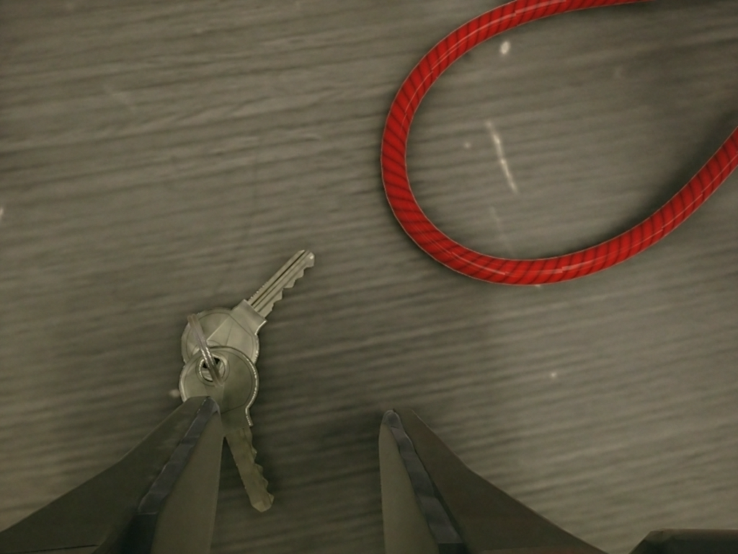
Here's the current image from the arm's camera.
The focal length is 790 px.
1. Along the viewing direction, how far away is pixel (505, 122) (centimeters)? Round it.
18 centimeters
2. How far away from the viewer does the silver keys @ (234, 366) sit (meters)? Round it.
0.16 meters
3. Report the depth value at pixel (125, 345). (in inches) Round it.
6 inches
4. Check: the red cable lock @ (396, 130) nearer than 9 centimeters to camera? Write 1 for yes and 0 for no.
0
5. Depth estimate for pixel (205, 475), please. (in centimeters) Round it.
13 centimeters
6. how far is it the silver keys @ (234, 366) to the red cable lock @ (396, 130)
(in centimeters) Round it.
6 centimeters
